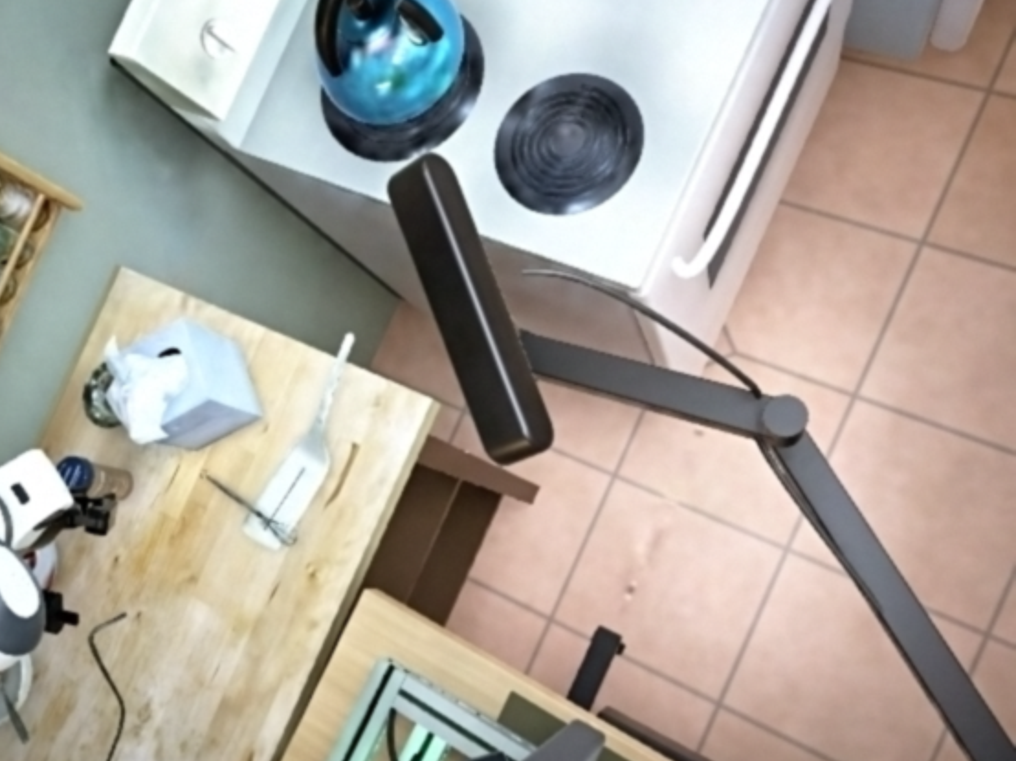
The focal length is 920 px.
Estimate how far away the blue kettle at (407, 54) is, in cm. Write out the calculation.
True size ≈ 18.6 cm
Edge pixels: (314, 54), (461, 54)
Size in pixels = 461 - 314 = 147 px
Distance from the camera = focal length * true size / size in pixels = 920 * 18.6 / 147 = 116.4 cm
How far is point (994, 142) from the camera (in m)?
1.809
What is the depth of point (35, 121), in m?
1.119
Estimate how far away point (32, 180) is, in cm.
103.5
